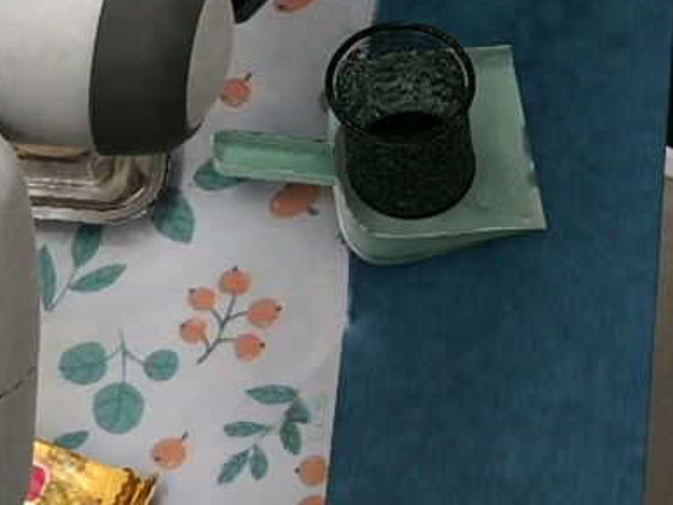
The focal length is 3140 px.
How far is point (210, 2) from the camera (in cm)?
132.8
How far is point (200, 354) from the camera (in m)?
1.955
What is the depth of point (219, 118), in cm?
205.3
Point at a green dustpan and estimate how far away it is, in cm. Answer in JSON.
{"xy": [250, 155], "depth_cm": 199.8}
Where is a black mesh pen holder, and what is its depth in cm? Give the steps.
Location: (418, 174)
Edge pixels: (399, 21), (399, 218)
Span in the image = 218 - 21 = 197 px
True span ≈ 12.8 cm
Distance = focal length * true span / span in the image = 3140 * 12.8 / 197 = 204.0 cm
